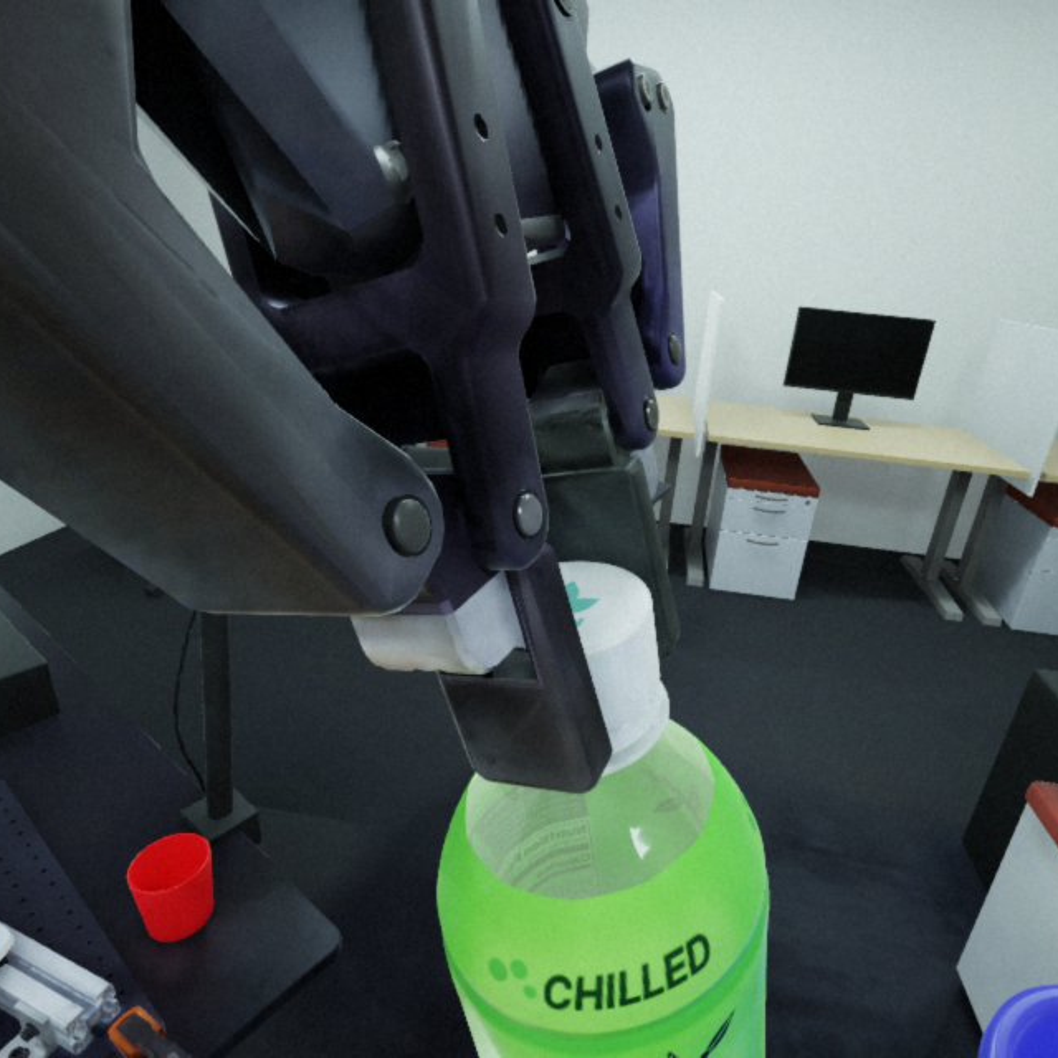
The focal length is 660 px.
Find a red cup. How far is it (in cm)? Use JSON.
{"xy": [164, 895], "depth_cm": 64.1}
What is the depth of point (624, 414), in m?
0.105
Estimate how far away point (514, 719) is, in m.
0.092
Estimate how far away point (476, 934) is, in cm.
11.0
